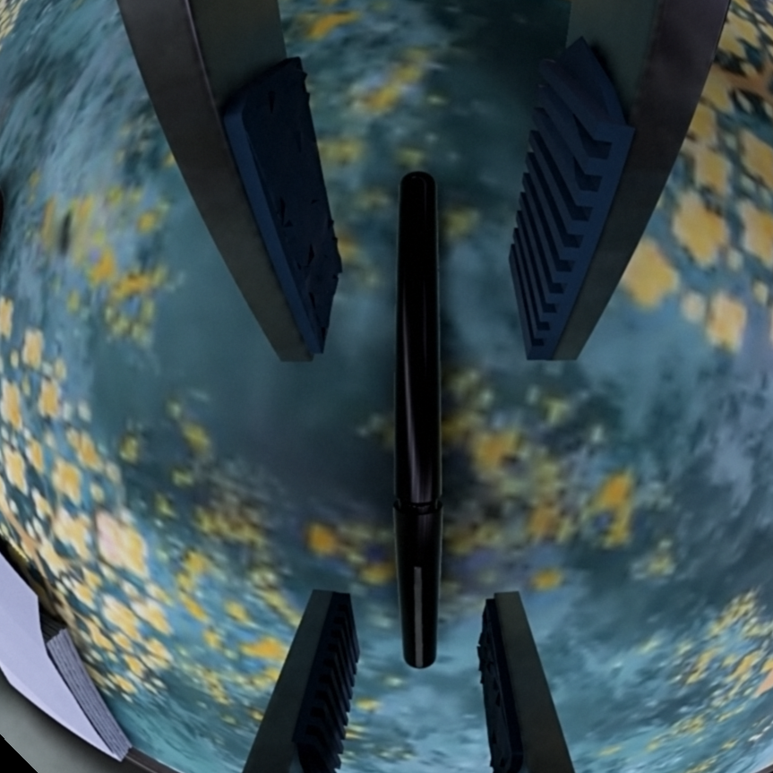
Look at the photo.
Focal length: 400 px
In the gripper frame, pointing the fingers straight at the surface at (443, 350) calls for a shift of 0.7 cm to the right and 6.3 cm up.
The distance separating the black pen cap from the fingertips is 0.9 cm.
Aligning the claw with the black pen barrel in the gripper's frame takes 0.1 cm to the left and 7.8 cm up.
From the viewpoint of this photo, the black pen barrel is 8.8 cm away.
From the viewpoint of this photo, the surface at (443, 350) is 9.9 cm away.
